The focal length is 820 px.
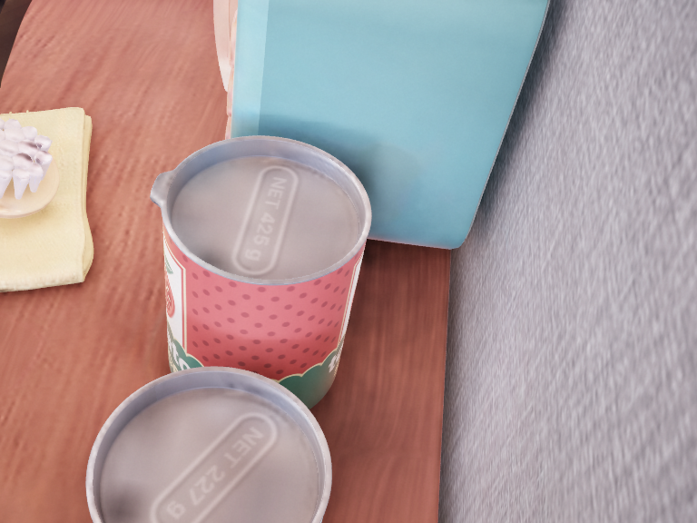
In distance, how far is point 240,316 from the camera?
9.77 inches

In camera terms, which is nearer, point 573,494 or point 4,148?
point 573,494

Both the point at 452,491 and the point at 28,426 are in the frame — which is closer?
the point at 28,426

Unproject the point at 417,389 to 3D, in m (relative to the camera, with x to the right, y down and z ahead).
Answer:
(0.027, 0.049, 0.317)

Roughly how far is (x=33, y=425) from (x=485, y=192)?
0.202 m

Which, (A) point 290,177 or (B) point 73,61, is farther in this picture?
(B) point 73,61

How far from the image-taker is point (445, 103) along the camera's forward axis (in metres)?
0.284

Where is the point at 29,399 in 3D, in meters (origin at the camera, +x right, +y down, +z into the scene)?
(-0.113, 0.049, 0.291)

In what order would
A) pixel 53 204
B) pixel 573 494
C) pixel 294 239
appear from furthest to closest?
pixel 53 204 → pixel 294 239 → pixel 573 494

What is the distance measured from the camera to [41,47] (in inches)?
16.77

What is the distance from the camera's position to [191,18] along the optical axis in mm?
462

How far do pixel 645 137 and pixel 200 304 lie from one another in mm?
140

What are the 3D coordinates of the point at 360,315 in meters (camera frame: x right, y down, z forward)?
(0.005, 0.022, 0.337)

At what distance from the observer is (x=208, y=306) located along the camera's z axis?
25.0 cm

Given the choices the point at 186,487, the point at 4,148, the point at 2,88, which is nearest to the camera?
the point at 186,487

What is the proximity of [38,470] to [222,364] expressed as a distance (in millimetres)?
72

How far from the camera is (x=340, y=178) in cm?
27.6

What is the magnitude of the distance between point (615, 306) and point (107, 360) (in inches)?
7.90

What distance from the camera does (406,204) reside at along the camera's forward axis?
0.321m

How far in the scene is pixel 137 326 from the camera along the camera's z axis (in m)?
0.318

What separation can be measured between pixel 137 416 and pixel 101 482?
22mm

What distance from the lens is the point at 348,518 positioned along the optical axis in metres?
0.278

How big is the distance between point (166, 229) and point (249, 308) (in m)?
0.034
